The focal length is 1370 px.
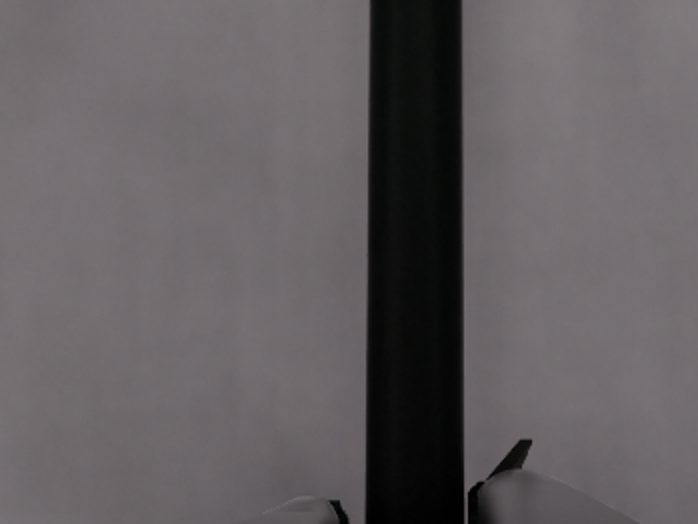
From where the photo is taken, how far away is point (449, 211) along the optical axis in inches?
3.07

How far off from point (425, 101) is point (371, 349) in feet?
0.047

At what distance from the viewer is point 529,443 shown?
81mm

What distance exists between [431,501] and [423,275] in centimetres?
1.3

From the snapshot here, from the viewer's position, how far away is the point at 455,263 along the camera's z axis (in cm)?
7.8

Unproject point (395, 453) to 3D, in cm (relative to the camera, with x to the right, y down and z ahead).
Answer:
(0.3, 1.1, 7.8)

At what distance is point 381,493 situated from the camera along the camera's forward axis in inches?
3.06

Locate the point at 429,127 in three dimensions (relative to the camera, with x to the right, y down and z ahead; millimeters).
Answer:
(5, -8, 78)

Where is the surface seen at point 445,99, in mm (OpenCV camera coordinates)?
(5, -9, 78)

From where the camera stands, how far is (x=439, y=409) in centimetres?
7.7

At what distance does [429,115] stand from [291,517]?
2.3 centimetres

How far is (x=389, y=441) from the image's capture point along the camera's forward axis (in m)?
0.078

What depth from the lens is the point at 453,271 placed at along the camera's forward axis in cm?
7.8

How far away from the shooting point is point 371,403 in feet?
0.258

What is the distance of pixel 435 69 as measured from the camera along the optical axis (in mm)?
78
